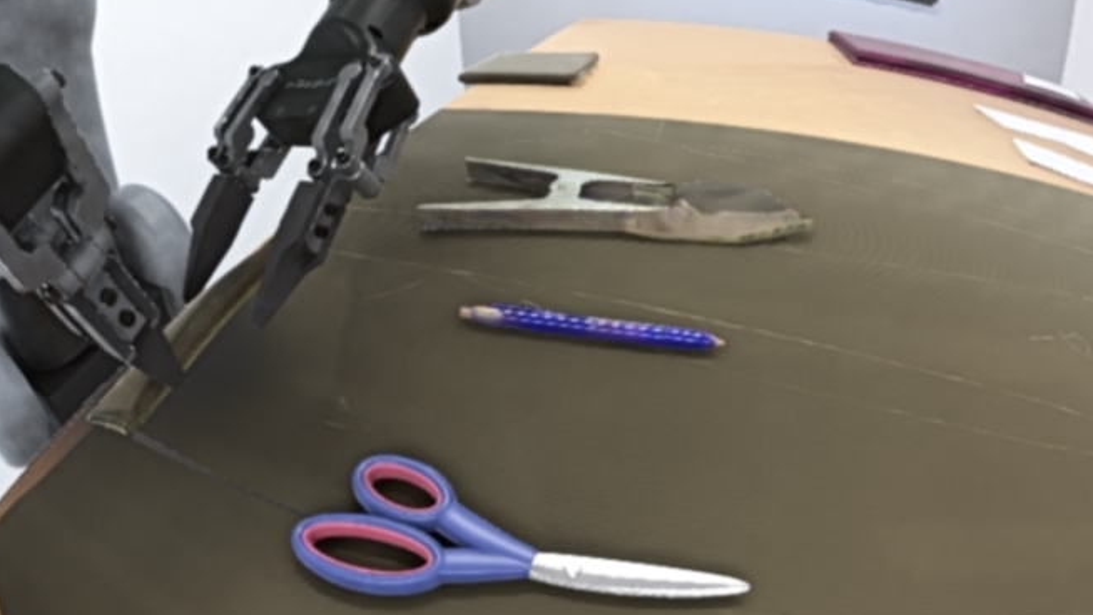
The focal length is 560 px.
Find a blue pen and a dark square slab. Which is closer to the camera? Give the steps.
Blue pen: pixel (555, 320), depth ≈ 31.4 cm
Dark square slab: pixel (554, 74), depth ≈ 78.2 cm
Compare the depths: 31.4 < 78.2
Answer: blue pen
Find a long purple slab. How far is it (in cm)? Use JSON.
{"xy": [878, 50], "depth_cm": 101.4}
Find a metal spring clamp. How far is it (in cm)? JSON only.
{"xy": [570, 199], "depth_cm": 41.7}
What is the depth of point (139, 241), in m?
0.41
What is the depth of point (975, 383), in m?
0.26
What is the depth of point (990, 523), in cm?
18.3
